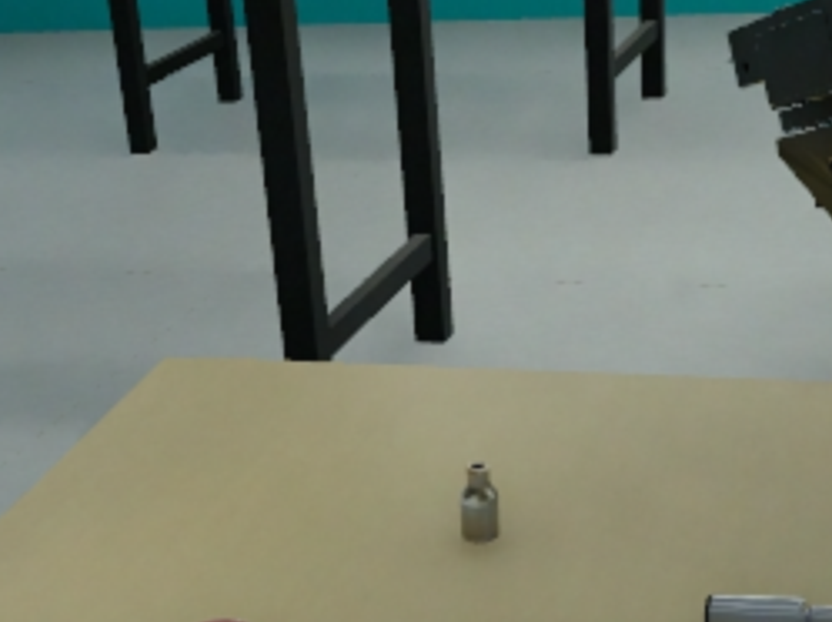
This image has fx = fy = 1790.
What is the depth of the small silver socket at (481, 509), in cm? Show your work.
True span ≈ 2.6 cm
Opposite edges: (481, 461), (481, 545)
Span in pixels = 545 − 461 = 84 px
Depth = focal length × true span ÷ span in pixels = 1790 × 2.6 ÷ 84 = 55.4 cm
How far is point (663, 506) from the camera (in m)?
0.55
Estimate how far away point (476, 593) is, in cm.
51.5
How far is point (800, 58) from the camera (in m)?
0.39
